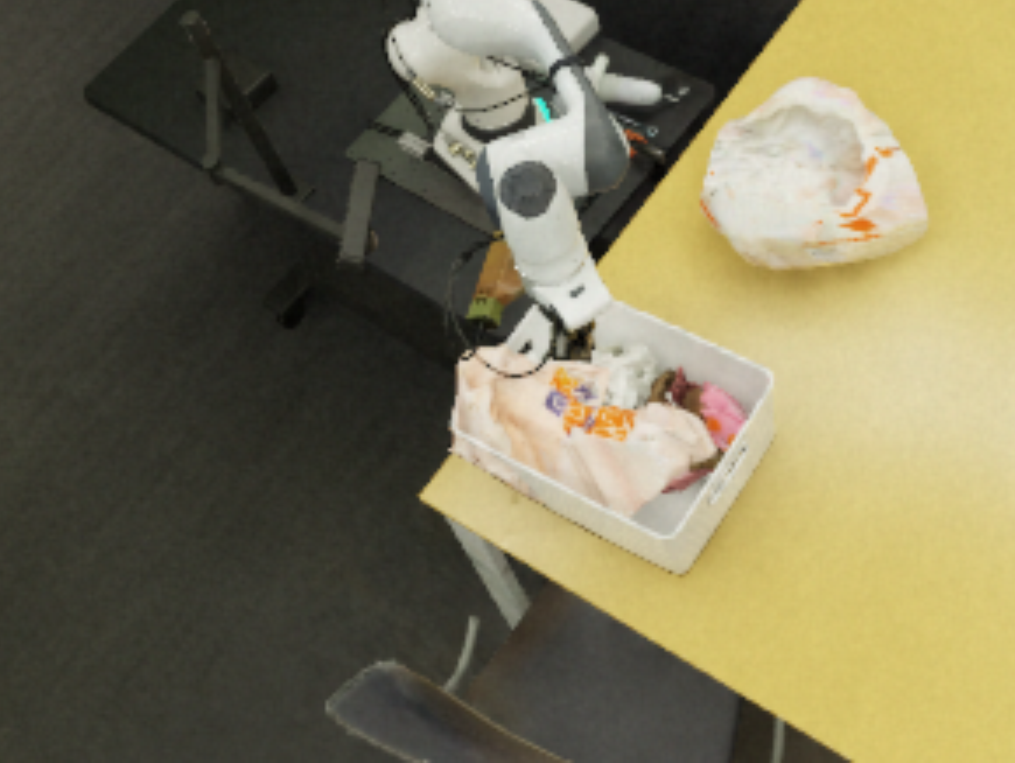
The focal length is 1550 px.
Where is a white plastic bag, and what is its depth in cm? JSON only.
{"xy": [796, 162], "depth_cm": 247.2}
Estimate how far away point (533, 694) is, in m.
2.338
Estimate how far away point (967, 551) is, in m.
2.088
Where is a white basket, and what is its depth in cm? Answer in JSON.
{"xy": [684, 540], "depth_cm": 206.5}
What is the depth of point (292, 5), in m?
3.027
